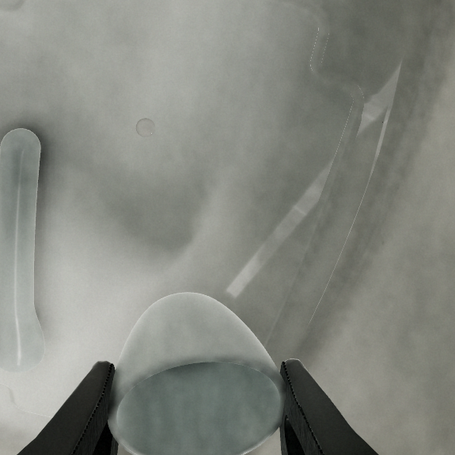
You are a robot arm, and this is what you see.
How far apart are the jaw tips and the pale utensil at <15, 203>, in centimetres? Round it. Tell me briefly.
Answer:
8 centimeters from the fingertips.
